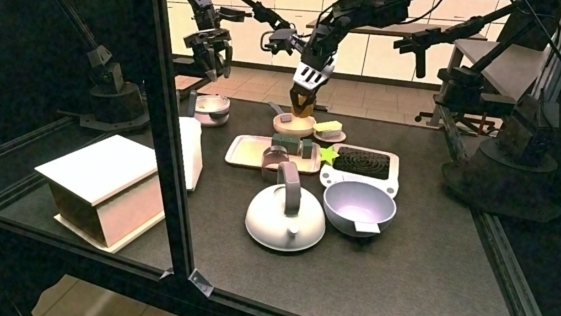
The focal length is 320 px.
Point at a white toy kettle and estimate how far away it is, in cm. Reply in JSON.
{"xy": [276, 207], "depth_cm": 50.4}
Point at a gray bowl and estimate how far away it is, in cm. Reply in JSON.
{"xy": [355, 218], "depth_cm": 58.1}
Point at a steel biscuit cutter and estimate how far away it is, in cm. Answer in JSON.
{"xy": [282, 158], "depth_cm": 69.5}
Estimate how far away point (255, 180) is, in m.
0.683
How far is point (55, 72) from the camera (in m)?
0.914
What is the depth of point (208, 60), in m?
0.765
